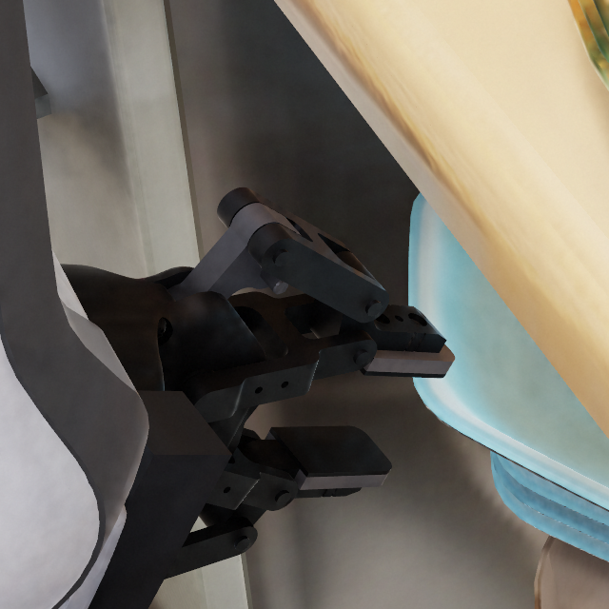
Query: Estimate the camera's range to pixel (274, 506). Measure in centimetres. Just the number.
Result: 78.5
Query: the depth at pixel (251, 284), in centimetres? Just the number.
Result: 72.5
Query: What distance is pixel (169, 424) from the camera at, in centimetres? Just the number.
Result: 64.1
